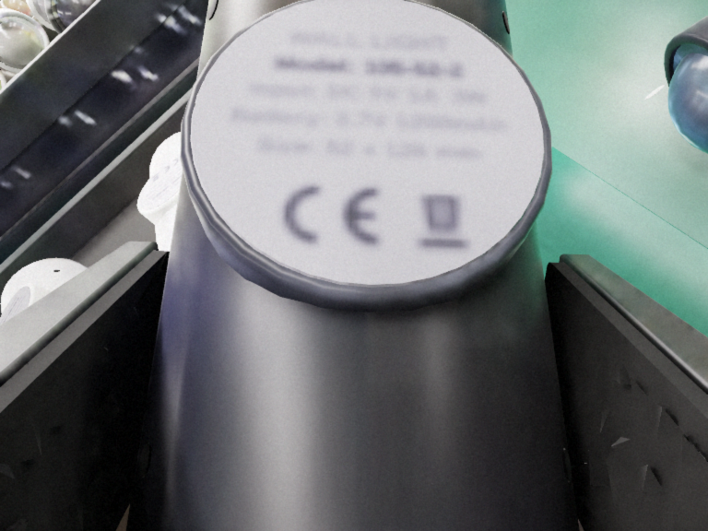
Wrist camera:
From where the picture was taken, pixel <534, 38> is about 0.28 metres away.
From where the picture was taken, pixel <544, 310> is about 0.06 metres away.
From where the picture was taken, pixel <538, 77> is about 0.26 metres away.
From where the picture was taken, pixel <520, 489> is about 0.05 metres away.
